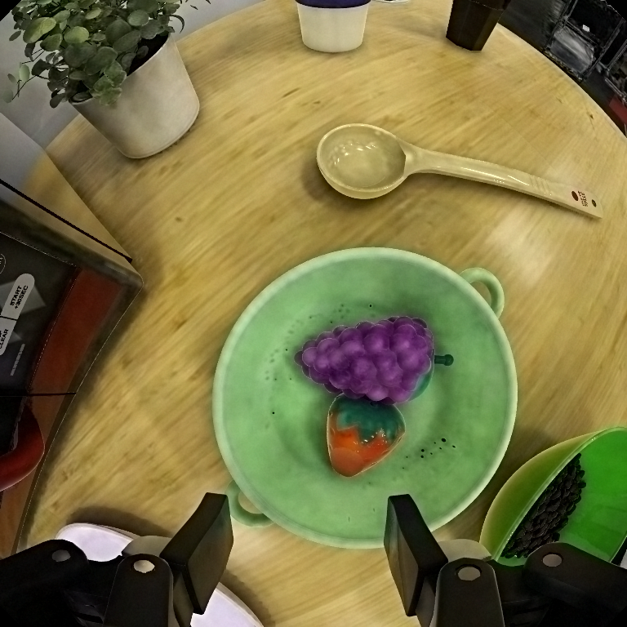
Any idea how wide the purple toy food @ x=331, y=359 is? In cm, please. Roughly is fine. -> about 4 cm
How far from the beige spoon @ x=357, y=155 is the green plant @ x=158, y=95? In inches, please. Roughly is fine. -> about 7 in
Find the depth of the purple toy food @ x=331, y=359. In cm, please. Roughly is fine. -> about 15 cm
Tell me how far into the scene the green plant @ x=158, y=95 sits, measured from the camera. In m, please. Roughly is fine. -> about 0.16 m
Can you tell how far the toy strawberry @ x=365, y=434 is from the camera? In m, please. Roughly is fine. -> about 0.13 m
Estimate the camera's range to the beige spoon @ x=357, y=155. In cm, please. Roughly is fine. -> about 20 cm
